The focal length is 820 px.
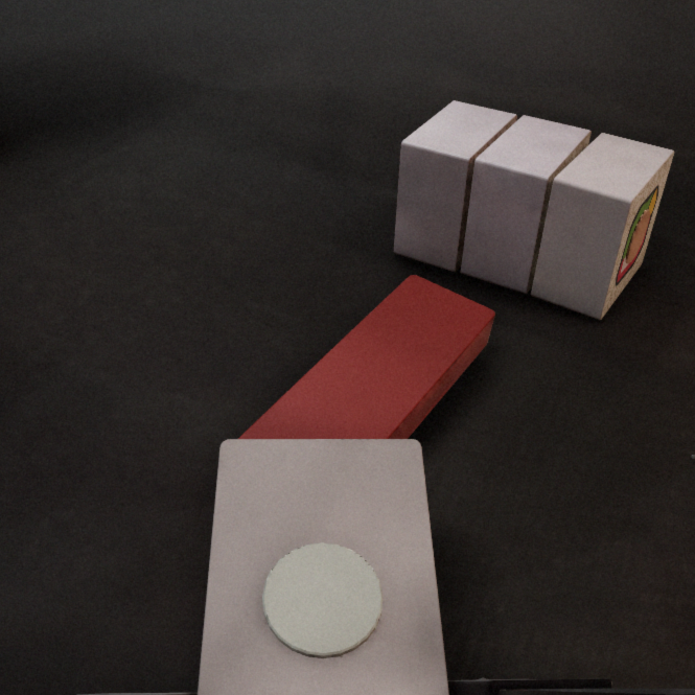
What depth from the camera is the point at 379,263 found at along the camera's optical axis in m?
0.251

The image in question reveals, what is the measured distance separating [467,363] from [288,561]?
0.092 m

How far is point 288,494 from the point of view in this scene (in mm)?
136

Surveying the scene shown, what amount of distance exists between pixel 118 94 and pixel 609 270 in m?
0.232

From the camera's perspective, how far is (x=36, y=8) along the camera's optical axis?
44.7 centimetres

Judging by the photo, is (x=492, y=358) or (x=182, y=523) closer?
(x=182, y=523)

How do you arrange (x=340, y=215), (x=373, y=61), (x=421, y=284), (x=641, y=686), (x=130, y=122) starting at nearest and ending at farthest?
1. (x=641, y=686)
2. (x=421, y=284)
3. (x=340, y=215)
4. (x=130, y=122)
5. (x=373, y=61)

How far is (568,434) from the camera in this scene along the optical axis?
194 mm

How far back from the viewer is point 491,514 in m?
0.174

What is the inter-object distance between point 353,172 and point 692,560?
0.182 m

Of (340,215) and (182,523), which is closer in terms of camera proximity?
(182,523)

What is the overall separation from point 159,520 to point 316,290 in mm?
92

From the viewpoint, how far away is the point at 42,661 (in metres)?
0.145

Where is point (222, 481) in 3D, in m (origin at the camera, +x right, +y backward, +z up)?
(-0.021, -0.137, -0.022)

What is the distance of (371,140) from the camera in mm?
321

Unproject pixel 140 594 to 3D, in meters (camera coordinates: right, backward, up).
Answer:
(-0.040, -0.156, -0.047)

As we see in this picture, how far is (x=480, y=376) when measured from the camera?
21.0 centimetres

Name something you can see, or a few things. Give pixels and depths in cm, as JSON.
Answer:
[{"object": "sushi slice", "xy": [572, 256], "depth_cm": 22.3}]
